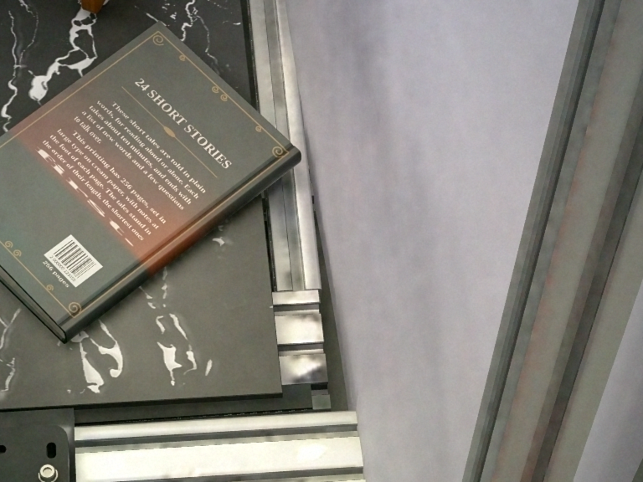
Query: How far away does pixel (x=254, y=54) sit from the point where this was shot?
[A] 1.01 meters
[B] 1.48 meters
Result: [B]
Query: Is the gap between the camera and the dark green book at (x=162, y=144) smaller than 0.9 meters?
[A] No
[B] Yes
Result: [A]
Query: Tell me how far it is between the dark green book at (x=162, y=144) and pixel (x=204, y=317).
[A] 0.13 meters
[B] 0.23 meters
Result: [A]
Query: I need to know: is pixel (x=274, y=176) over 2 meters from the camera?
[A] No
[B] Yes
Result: [A]
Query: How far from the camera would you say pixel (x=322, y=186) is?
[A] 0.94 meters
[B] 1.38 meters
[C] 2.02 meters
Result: [B]
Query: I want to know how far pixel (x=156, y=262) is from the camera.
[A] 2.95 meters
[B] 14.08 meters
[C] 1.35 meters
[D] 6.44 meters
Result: [C]
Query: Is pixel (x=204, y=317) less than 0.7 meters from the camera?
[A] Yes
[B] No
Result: [B]
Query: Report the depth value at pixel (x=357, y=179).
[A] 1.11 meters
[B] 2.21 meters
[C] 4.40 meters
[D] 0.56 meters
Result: [A]
